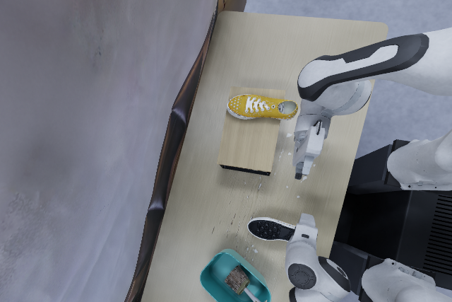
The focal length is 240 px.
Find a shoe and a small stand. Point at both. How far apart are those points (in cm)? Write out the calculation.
Shoe: pixel (279, 229), depth: about 89.0 cm
Small stand: pixel (241, 138), depth: about 88.7 cm
Difference in the image plane: about 36.4 cm
Depth difference = 89.0 - 88.7 = 0.3 cm
Total distance = sqrt(difference in the image plane^2 + depth difference^2) = sqrt(36.4^2 + 0.3^2) = 36.4 cm
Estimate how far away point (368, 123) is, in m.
1.601
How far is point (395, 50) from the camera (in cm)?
41.8
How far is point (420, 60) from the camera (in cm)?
39.6
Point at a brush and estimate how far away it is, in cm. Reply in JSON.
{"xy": [235, 276], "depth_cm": 98.3}
